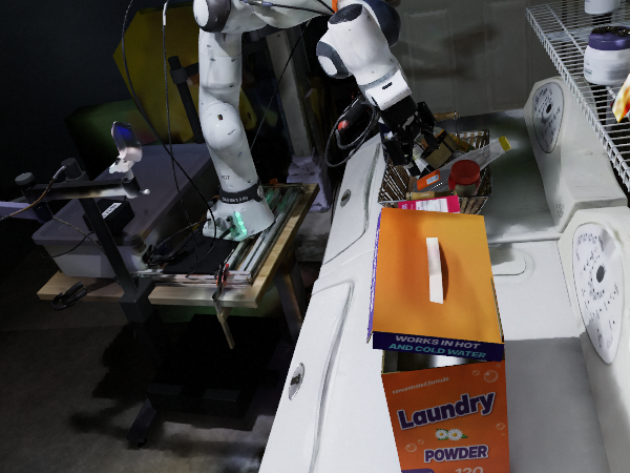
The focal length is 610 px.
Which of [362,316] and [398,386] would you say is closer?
[398,386]

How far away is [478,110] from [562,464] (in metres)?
2.42

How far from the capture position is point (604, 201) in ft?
4.12

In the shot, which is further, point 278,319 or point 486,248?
point 278,319

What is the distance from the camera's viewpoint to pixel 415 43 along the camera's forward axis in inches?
115.49

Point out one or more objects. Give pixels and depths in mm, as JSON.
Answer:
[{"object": "detergent box", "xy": [445, 300], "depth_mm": 780}]

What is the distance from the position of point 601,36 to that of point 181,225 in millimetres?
1291

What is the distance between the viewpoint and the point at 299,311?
6.456ft

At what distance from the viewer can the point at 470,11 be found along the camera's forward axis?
9.141 feet

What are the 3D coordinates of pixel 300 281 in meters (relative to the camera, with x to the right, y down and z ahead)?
(-0.046, 0.145, 1.986)

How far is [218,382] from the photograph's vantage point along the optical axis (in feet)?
7.16

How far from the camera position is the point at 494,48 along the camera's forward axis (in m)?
2.86

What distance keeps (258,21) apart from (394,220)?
77.5cm

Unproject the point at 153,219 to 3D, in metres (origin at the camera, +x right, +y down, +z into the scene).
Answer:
(-0.465, -0.050, 1.770)

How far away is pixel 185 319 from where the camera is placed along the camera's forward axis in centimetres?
283.9

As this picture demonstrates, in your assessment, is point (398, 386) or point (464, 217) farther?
point (464, 217)

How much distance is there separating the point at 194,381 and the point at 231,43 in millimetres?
1230

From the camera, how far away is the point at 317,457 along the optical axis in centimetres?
100.0
